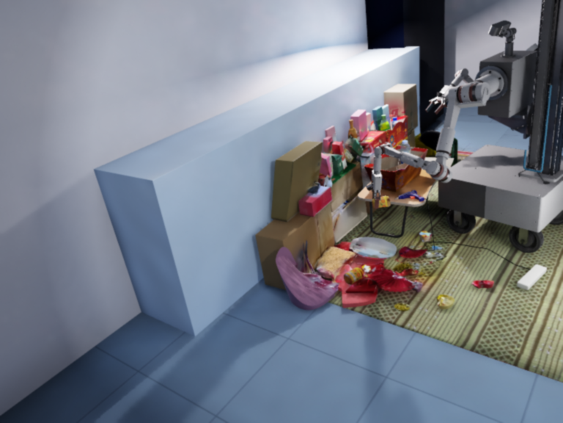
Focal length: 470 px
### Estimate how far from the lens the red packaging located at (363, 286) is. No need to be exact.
241 cm

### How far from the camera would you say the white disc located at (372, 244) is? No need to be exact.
281 cm

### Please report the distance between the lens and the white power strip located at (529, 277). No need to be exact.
232 cm

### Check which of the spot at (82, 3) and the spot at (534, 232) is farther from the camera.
the spot at (534, 232)

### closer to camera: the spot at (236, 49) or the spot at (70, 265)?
the spot at (70, 265)

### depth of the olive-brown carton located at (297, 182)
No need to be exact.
254 cm

